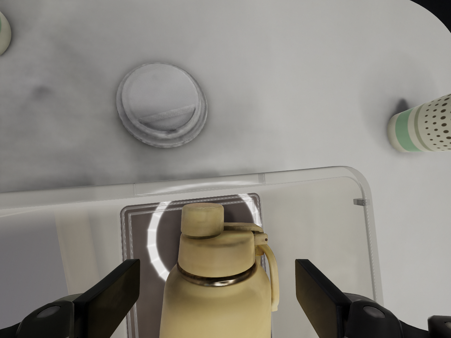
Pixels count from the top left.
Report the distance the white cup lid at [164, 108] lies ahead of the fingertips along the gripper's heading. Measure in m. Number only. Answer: 0.057
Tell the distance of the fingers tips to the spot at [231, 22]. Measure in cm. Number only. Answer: 26.3
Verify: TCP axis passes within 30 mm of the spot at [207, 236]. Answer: Yes.
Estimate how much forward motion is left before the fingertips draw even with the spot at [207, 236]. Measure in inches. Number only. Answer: 0.9
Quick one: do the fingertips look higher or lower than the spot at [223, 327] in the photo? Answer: Higher.
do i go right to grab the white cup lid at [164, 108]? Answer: No.
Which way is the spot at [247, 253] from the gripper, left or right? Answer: right
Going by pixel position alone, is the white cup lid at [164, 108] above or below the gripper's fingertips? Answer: Above.
